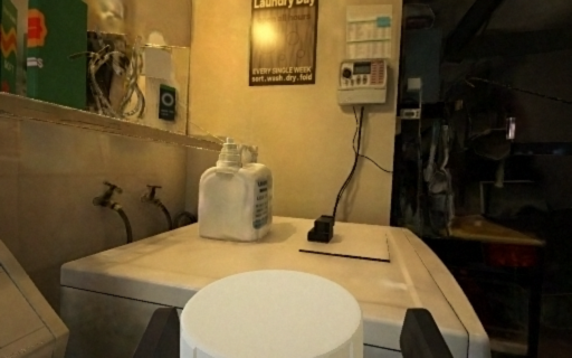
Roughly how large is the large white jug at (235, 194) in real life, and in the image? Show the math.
Real size ~ 26.2 cm
Edges: (233, 241), (238, 143)
Size in pixels = sqrt((238 - 233)**2 + (241 - 143)**2) = 98 px
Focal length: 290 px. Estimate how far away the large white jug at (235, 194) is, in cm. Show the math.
Distance = focal length * real size / size in pixels = 290 * 26.2 / 98 = 77.5 cm
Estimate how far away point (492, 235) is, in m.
1.315
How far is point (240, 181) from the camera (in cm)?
71.3
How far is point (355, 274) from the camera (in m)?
0.533
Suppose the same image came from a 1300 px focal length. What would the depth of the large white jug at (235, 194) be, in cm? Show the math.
Distance = focal length * real size / size in pixels = 1300 * 26.2 / 98 = 347.6 cm
